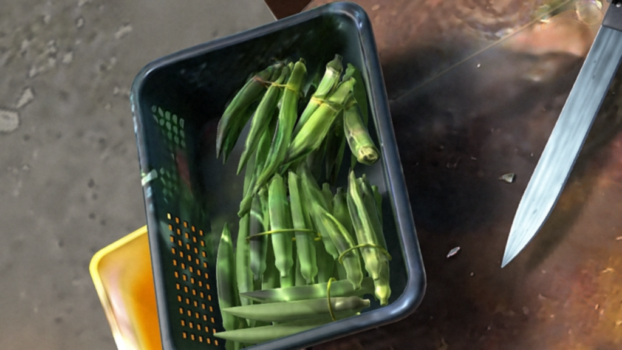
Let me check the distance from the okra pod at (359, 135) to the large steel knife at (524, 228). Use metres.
about 0.19 m
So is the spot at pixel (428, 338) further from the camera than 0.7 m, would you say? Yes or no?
yes
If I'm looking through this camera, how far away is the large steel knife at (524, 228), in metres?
about 1.54 m
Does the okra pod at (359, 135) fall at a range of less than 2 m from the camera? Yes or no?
yes
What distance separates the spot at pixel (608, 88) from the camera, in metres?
about 1.57 m
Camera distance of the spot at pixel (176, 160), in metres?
about 1.67 m
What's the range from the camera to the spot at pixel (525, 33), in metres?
about 1.65 m
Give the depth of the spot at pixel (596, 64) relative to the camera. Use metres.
about 1.58 m
